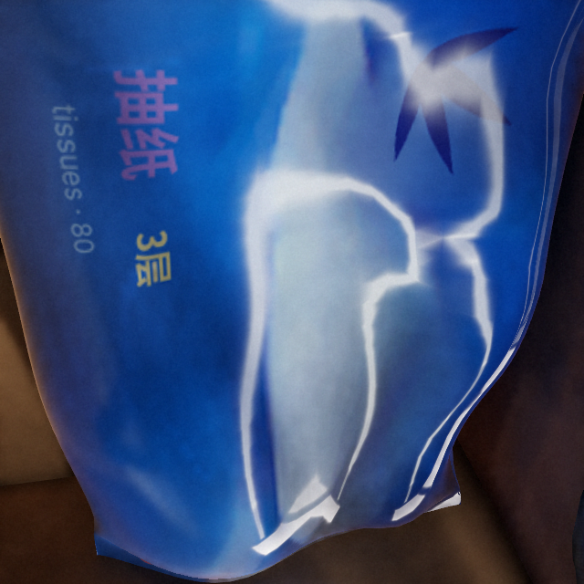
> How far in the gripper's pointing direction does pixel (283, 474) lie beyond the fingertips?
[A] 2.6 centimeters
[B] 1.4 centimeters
B
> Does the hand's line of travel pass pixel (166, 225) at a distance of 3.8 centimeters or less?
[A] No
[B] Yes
A
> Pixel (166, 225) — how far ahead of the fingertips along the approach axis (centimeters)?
2.0 centimeters.
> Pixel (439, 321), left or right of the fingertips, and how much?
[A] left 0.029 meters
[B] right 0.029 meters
B
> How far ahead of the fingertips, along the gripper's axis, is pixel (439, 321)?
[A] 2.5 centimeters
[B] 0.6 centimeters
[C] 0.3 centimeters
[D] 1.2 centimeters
A
